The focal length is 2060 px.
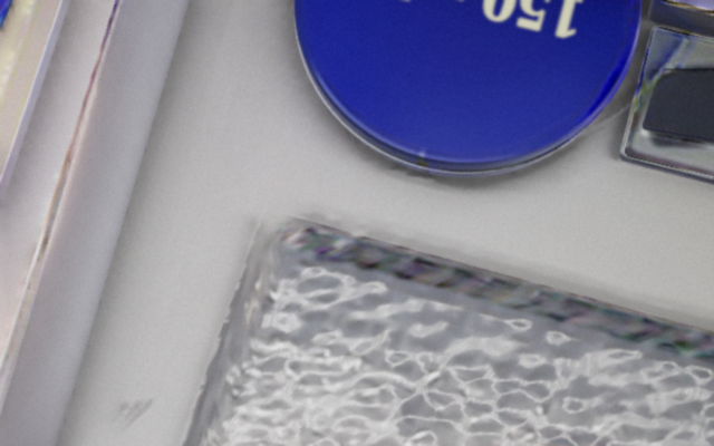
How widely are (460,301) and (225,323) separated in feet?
0.218

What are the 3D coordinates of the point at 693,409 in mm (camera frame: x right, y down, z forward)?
(89, 49, 546)

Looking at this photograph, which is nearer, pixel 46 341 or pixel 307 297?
pixel 46 341

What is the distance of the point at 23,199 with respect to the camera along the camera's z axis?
1.647 feet

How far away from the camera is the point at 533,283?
0.568 meters

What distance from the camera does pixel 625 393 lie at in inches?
21.56

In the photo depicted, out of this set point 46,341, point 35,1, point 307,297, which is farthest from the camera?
point 307,297

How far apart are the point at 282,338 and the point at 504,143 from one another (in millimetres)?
80

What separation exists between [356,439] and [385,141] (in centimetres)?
8.0

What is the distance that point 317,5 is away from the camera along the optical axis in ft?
1.844

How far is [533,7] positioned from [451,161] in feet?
0.157

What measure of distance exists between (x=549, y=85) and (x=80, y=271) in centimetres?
13.4

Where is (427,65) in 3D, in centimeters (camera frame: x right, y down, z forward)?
(1.9, -4.3, 55.6)

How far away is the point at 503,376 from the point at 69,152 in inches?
5.20

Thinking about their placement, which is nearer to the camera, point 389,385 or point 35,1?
point 35,1

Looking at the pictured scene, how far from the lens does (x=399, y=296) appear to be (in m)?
0.557

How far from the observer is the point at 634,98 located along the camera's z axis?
0.573 metres

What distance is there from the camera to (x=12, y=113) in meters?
0.477

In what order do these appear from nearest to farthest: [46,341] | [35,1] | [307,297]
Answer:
[35,1] → [46,341] → [307,297]

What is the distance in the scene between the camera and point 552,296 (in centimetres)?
56.6

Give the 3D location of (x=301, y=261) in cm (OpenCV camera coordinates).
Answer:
(-1.5, 1.0, 56.1)

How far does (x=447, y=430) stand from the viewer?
54.7cm
